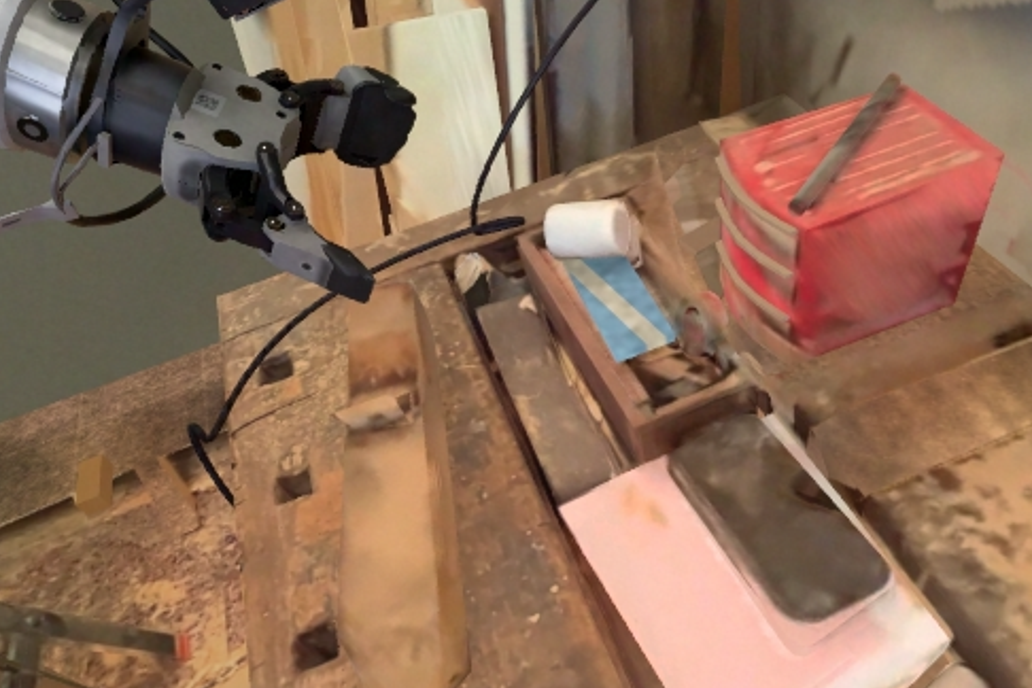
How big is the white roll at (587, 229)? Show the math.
True span ≈ 8.3 cm
Endpoints: (544, 233), (630, 226)
Apparent span = √((630 - 544)² + (233 - 226)²) = 86 px
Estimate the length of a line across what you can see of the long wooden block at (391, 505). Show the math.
True span ≈ 7.8 cm
Endpoints: (342, 511), (451, 499)
Apparent span = √((451 - 342)² + (511 - 499)²) = 110 px
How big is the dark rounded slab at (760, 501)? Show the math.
True span ≈ 17.4 cm
Endpoints: (710, 431), (850, 624)
Apparent span = √((850 - 710)² + (624 - 431)²) = 238 px
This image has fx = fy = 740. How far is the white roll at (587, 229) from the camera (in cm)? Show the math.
Distance from the camera = focal length × true span / apparent span = 740 × 8.3 / 86 = 71.4 cm
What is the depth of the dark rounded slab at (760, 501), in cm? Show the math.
Distance from the camera = focal length × true span / apparent span = 740 × 17.4 / 238 = 54.1 cm
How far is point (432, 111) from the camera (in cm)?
85.5
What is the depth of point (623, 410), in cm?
58.4
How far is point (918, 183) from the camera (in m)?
0.49
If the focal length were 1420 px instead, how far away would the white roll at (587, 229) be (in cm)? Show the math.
Distance from the camera = focal length × true span / apparent span = 1420 × 8.3 / 86 = 137.0 cm
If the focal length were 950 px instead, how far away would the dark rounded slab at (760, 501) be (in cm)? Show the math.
Distance from the camera = focal length × true span / apparent span = 950 × 17.4 / 238 = 69.5 cm
